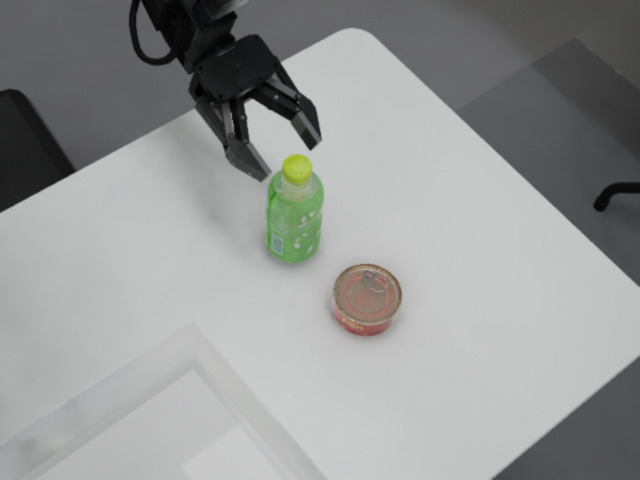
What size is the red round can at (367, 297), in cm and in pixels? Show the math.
True span: about 8.1 cm
Edge pixels: (367, 263), (367, 335)
Span in pixels = 335 - 263 = 72 px
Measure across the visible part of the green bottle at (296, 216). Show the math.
True span: about 6.2 cm
Edge pixels: (265, 214), (321, 218)
Span in pixels = sqrt((321 - 265)^2 + (218 - 214)^2) = 56 px
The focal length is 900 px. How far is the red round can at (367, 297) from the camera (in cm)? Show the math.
Depth = focal length * true span / span in pixels = 900 * 8.1 / 72 = 101.2 cm
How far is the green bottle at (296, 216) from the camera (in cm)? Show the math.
Depth = focal length * true span / span in pixels = 900 * 6.2 / 56 = 99.6 cm
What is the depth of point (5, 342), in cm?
95.8
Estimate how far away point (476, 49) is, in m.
2.30
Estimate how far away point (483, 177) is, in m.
1.11
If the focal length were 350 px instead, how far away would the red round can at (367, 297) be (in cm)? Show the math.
Depth = focal length * true span / span in pixels = 350 * 8.1 / 72 = 39.4 cm
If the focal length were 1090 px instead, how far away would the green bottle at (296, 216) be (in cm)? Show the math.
Depth = focal length * true span / span in pixels = 1090 * 6.2 / 56 = 120.7 cm
